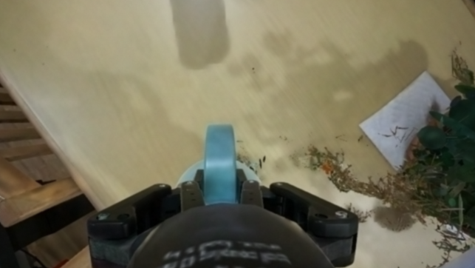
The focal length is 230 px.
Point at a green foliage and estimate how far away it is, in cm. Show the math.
Pixel: (430, 132)
Edge pixels: (432, 125), (432, 149)
Size in the image = 149 − 125 = 24 px
Actual size ≈ 2.3 cm
Distance = focal length × actual size ÷ size in the image = 230 × 2.3 ÷ 24 = 22.0 cm
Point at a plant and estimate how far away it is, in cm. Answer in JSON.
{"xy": [467, 157], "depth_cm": 19.6}
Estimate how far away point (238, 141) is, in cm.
40.2
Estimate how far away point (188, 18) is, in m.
0.40
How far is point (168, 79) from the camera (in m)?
0.41
